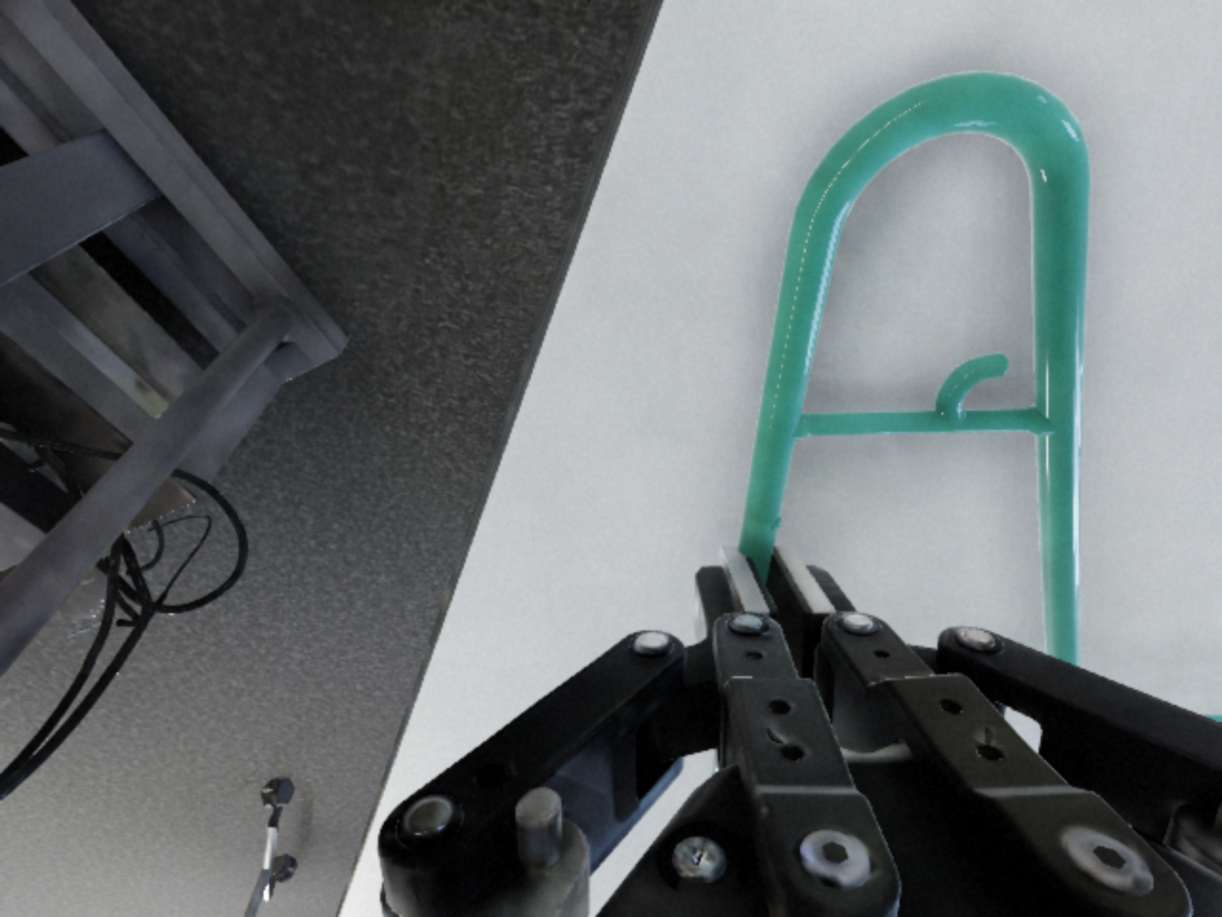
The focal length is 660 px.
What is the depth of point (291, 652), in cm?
146.7
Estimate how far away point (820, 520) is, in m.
0.175
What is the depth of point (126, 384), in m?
0.841
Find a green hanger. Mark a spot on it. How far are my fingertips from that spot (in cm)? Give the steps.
Where the fingertips would meet: pixel (750, 579), depth ≈ 16.6 cm
Green hanger: pixel (1058, 358), depth ≈ 12.0 cm
Ahead = object depth - fingertip depth = 12.0 - 16.6 = -4.6 cm
Right of the fingertips ≈ 4.6 cm
Down from the fingertips ≈ -4.9 cm
Distance = √(ahead² + right² + down²) = √((-4.6)² + 4.6² + (-4.9)²) = 8.1 cm
